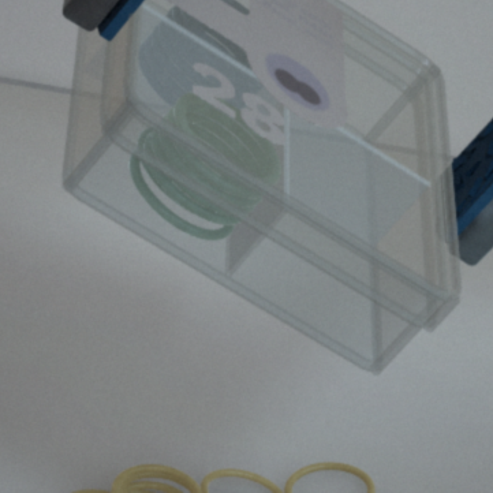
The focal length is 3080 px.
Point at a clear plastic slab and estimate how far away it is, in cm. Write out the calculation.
Position in the image: (245, 81)
Opposite edges: (132, 13), (455, 209)
Apparent size = √((455 − 132)² + (209 − 13)²) = 378 px
True size ≈ 6.5 cm
Depth = focal length × true size ÷ apparent size = 3080 × 6.5 ÷ 378 = 53.0 cm
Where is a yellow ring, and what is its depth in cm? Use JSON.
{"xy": [115, 488], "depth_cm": 67.9}
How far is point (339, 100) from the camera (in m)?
0.514
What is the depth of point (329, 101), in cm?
51.2
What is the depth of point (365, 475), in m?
0.697
